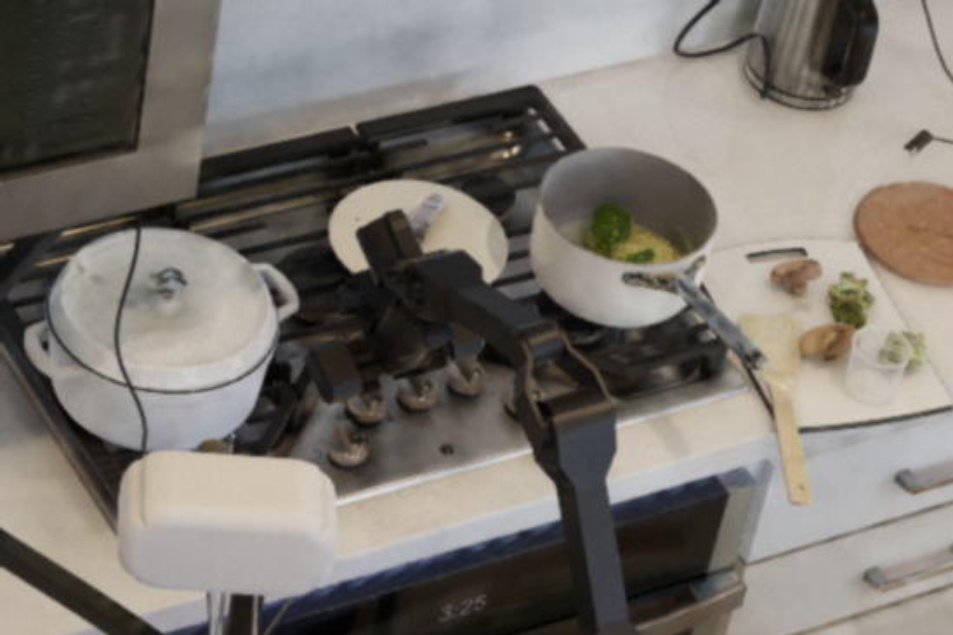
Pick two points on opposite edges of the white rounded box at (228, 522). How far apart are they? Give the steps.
Physical size ≈ 17.7 cm
Edges: (136, 581), (317, 467)
Size in the image = √((317 - 136)² + (581 - 467)²) = 214 px
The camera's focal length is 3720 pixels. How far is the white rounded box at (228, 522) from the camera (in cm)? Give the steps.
Distance from the camera = focal length × physical size / size in the image = 3720 × 17.7 / 214 = 307.7 cm
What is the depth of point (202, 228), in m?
4.207
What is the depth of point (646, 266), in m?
4.033
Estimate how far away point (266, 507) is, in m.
3.049
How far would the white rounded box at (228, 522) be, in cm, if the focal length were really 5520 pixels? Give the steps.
Distance from the camera = focal length × physical size / size in the image = 5520 × 17.7 / 214 = 456.6 cm
